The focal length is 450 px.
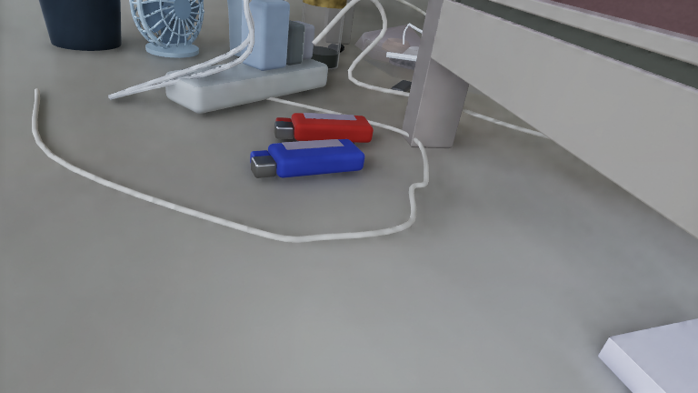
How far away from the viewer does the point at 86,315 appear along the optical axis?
18.4 cm

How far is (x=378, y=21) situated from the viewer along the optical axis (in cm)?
97.1

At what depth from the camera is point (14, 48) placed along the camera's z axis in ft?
1.543

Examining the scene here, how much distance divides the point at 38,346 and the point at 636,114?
9.60 inches

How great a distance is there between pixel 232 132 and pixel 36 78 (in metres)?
0.201

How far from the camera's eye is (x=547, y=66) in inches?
8.62

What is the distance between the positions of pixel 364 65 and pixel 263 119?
0.878 feet

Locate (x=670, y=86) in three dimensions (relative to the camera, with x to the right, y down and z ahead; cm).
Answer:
(11.4, -3.9, 15.9)

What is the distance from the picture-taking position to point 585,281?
25.1 centimetres

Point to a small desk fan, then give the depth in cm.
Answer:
(177, 15), 50.7 cm

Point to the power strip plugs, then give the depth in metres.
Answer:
(264, 23), 0.405 metres

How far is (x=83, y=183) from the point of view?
26.8cm

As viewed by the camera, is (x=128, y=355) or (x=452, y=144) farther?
(x=452, y=144)

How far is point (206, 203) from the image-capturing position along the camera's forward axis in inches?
10.53

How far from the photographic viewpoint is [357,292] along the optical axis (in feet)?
0.715

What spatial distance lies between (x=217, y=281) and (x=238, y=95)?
9.27 inches

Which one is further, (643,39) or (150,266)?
(150,266)

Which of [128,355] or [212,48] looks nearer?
[128,355]

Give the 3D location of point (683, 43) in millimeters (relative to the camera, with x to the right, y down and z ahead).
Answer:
(115, -53, 154)
